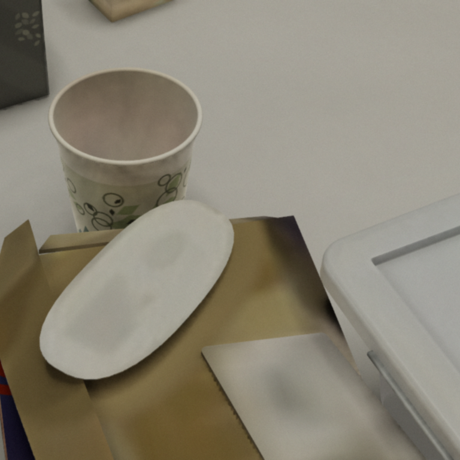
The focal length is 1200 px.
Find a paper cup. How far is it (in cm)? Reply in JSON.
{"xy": [154, 132], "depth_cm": 74.4}
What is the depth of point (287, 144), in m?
0.850
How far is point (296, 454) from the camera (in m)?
0.559
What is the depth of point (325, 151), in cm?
84.7
